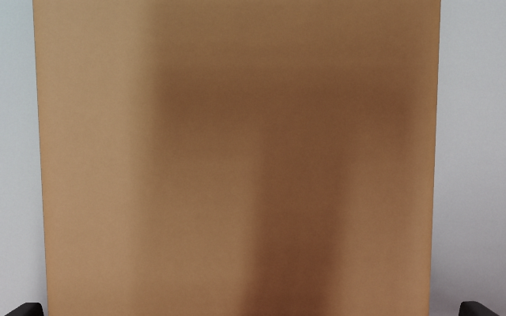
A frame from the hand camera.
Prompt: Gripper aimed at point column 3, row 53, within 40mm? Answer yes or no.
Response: No.

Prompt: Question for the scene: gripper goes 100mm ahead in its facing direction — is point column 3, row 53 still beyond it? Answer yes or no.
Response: No.

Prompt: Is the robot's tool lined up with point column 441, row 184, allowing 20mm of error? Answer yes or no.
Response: No.

